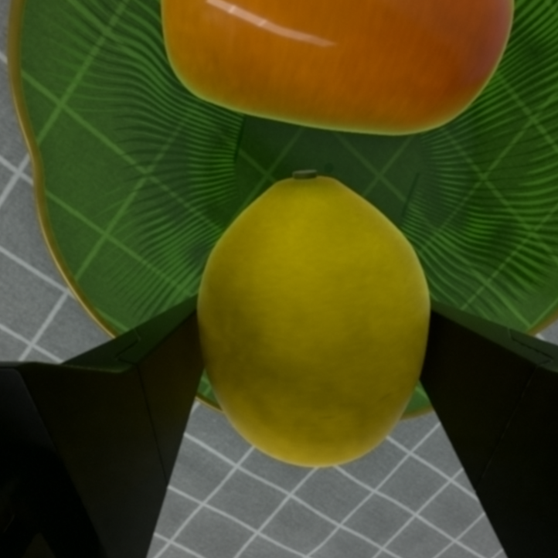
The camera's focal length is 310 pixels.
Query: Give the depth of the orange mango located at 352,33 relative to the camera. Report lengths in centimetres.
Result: 9.3 centimeters
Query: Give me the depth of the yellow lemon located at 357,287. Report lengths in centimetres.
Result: 6.3 centimeters
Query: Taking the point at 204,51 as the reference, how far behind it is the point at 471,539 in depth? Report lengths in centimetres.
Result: 13.9 centimeters
